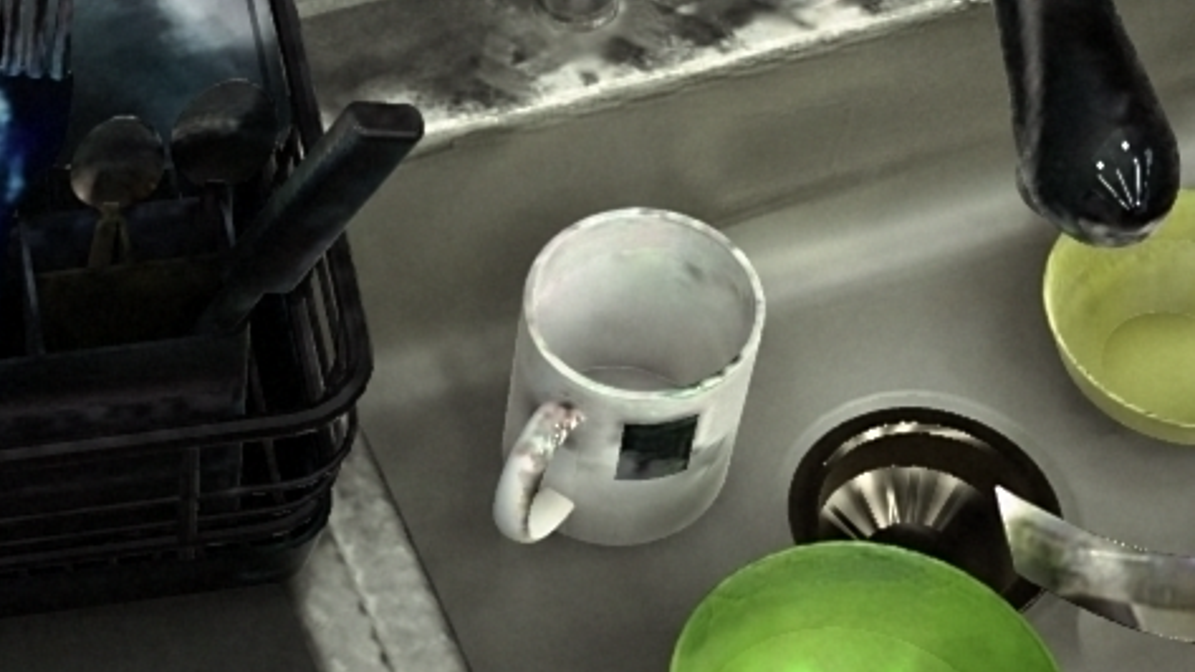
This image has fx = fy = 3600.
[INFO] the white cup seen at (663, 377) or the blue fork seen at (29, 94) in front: blue fork
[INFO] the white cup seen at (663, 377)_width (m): 0.084
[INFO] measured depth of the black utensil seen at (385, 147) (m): 0.975
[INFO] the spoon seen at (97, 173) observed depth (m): 1.078
